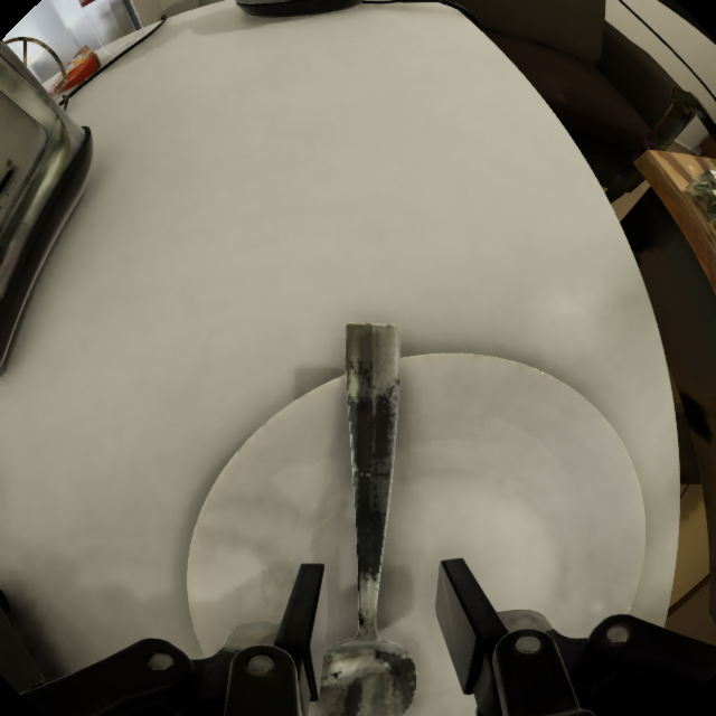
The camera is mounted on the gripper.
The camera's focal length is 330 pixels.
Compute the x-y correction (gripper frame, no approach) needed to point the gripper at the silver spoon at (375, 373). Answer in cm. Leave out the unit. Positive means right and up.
-0.2, +6.6
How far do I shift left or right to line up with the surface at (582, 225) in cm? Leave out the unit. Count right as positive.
+11.0
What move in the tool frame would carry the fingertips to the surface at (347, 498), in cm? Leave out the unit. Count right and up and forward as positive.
-1.1, +2.5, +1.7
